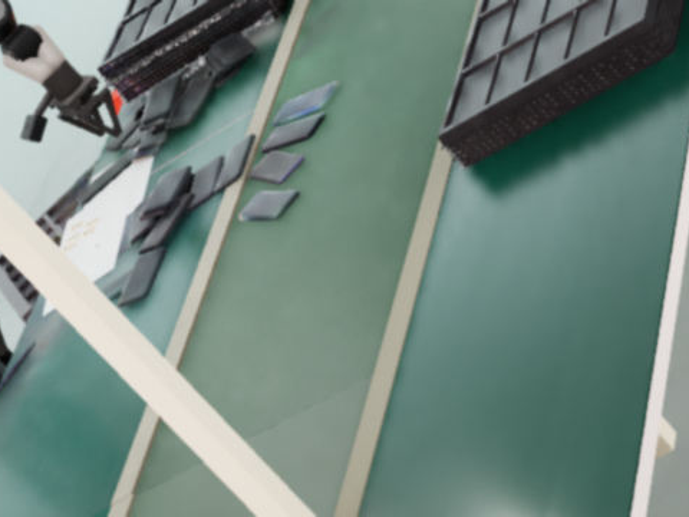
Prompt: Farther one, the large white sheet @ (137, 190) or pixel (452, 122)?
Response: The large white sheet @ (137, 190).

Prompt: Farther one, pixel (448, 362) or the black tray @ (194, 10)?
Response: The black tray @ (194, 10).

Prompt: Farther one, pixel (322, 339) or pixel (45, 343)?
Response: Pixel (45, 343).

